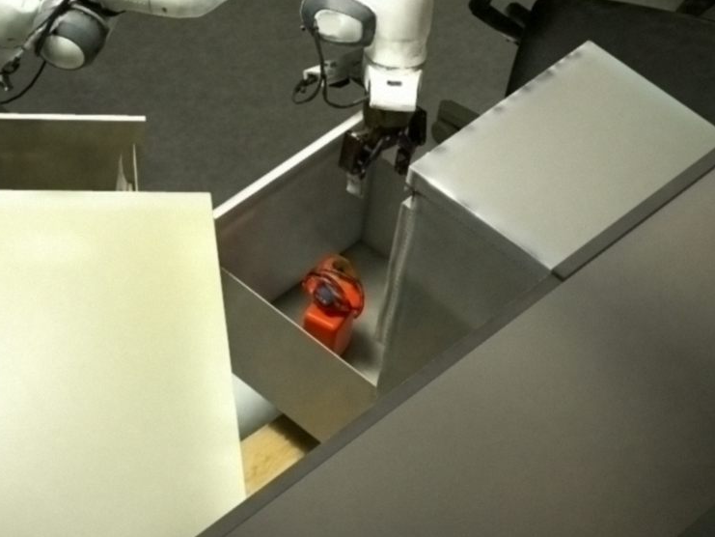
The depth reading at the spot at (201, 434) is 350 centimetres.
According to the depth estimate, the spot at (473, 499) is 291 centimetres from the camera.
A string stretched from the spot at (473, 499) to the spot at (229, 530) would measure 24 centimetres.
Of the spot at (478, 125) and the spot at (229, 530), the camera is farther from the spot at (478, 125).
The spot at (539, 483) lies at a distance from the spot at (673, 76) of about 301 centimetres.
